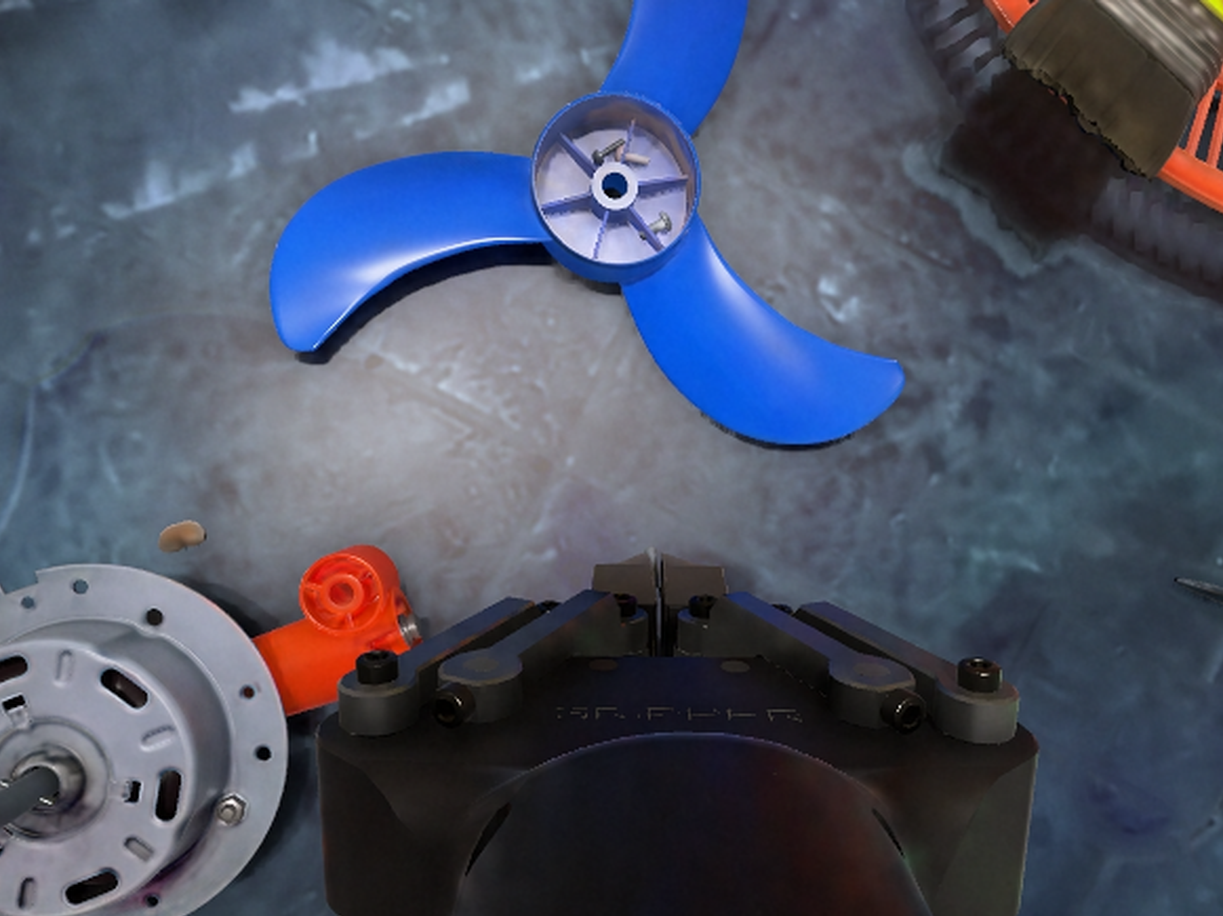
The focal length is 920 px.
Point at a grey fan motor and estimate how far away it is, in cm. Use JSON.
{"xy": [70, 828], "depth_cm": 21.8}
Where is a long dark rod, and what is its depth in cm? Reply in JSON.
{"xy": [1209, 592], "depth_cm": 29.9}
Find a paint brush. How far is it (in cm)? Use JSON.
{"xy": [1066, 45], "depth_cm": 22.9}
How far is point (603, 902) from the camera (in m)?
0.068
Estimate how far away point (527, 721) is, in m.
0.121
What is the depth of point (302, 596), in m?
0.252
